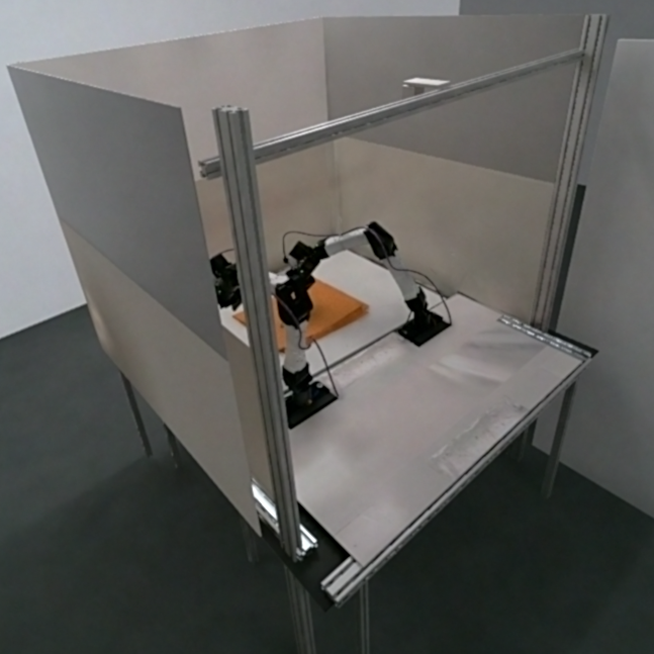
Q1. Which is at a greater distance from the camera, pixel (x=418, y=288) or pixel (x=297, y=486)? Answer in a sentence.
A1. I'd go with pixel (x=418, y=288).

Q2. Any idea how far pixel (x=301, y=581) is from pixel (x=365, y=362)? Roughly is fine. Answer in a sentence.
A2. My estimate is 0.8 meters.

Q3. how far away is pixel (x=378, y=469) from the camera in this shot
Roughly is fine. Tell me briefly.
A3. 1.6 meters, roughly.

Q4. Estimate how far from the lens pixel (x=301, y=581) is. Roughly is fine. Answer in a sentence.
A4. That's 1.3 meters.

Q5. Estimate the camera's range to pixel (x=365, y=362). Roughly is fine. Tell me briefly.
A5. Estimated at 1.9 meters.

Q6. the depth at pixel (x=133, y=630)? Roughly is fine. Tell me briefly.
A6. 2.0 meters or so.

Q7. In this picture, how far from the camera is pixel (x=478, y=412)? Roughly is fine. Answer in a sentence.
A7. It's about 1.7 meters away.

